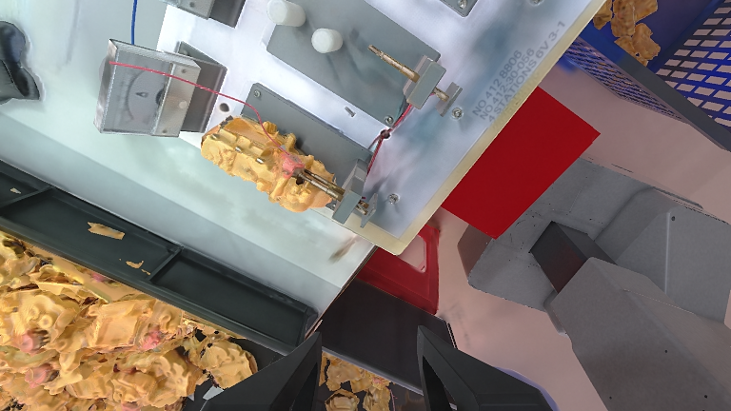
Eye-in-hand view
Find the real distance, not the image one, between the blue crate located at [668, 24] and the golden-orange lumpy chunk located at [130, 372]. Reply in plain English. Close to 144.0 cm.
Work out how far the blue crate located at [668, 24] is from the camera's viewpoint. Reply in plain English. Looks like 90.2 cm.
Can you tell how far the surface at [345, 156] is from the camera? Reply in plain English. Roughly 29.5 cm from the viewpoint.
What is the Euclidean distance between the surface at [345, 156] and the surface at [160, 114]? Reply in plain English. Roughly 14.7 cm.
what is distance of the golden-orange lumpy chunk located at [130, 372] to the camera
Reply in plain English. 44.4 cm.
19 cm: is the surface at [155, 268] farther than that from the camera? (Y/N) Y
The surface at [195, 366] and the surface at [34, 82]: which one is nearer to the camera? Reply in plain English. the surface at [34, 82]
